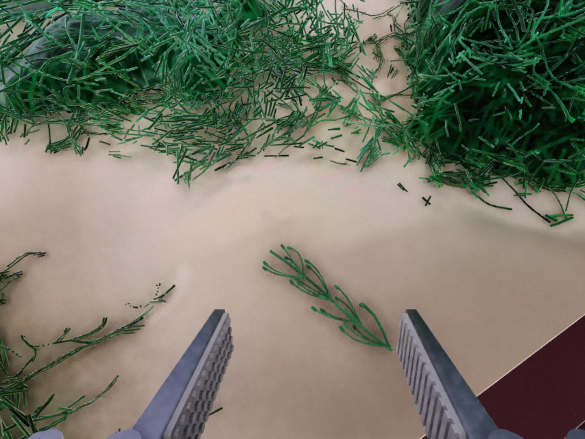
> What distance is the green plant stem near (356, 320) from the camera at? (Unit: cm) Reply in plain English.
19.2 centimeters from the camera.
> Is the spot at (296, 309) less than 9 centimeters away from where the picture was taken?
no
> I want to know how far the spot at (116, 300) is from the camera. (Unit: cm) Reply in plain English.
Estimated at 22.5 centimeters.
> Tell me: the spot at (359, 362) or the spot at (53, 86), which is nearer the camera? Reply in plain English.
The spot at (359, 362), by the look of it.
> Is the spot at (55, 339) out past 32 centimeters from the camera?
no
